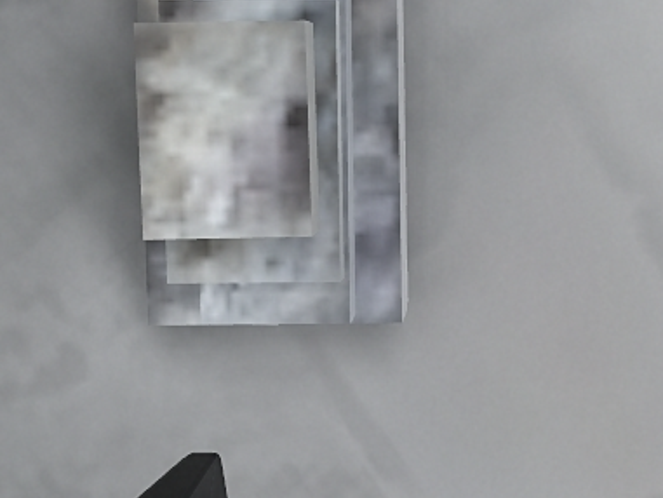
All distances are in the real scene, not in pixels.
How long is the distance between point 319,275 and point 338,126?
2.8 cm

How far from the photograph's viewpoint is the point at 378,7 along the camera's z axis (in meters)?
0.218

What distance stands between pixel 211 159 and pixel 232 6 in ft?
0.095

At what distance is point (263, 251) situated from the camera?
215mm

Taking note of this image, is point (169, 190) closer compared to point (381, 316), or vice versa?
point (169, 190)

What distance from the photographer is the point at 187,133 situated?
205 millimetres

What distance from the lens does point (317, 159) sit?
0.211 metres

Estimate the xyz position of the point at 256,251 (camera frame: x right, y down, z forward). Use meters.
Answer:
(-0.014, 0.000, 0.215)

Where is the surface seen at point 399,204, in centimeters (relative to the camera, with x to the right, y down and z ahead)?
(1.3, -0.9, 22.3)

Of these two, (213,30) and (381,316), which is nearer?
(213,30)

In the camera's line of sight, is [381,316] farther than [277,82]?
Yes

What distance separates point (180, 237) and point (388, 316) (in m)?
0.045

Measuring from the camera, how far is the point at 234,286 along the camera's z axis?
22.2 centimetres

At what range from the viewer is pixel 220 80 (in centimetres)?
20.3

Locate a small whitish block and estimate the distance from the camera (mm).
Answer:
(256,171), 204 mm

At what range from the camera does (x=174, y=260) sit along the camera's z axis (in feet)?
0.715

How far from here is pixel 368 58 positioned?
220 millimetres
